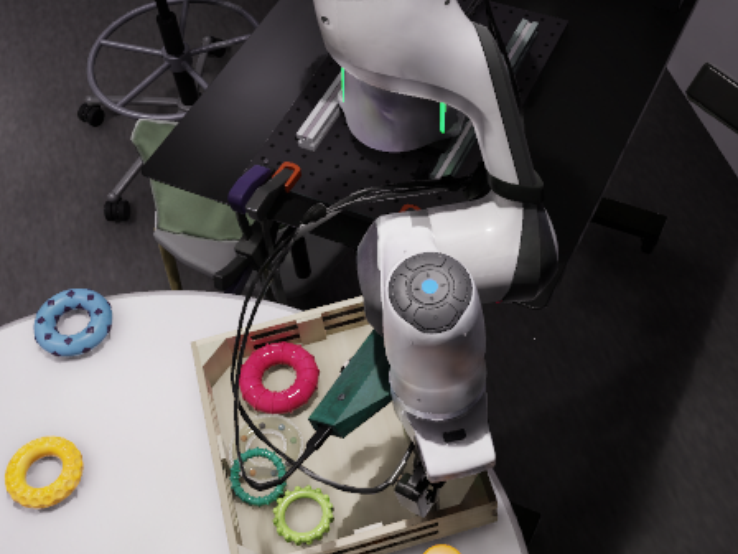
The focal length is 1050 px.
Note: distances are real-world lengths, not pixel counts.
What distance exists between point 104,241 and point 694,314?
152.6 cm

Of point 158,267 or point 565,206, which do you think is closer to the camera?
point 565,206

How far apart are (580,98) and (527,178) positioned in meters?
0.646

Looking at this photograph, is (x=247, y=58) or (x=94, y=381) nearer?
(x=94, y=381)

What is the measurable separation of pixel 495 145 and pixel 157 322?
0.606 meters

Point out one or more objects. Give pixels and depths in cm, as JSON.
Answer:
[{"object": "lime green ring", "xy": [289, 531], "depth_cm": 113.2}, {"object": "pinkish-red ring", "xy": [252, 386], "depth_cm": 122.7}, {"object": "blue ring", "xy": [102, 305], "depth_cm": 132.5}, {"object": "yellow-orange ring", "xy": [35, 502], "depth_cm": 118.1}]

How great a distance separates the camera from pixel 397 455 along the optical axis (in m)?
1.187

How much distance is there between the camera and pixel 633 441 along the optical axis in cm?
234.2

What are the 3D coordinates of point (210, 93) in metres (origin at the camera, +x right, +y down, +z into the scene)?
(-0.233, -0.270, 1.568)

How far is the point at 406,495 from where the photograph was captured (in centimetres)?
101.6

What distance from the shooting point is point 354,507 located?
1.155m

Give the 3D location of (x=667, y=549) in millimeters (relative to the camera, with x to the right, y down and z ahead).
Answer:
(631, 575, 2186)

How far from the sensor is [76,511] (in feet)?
3.900

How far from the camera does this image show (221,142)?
150.6 centimetres

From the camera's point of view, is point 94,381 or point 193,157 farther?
point 193,157

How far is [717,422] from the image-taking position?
2.350 metres

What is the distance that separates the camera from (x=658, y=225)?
8.442ft

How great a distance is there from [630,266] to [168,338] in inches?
62.83
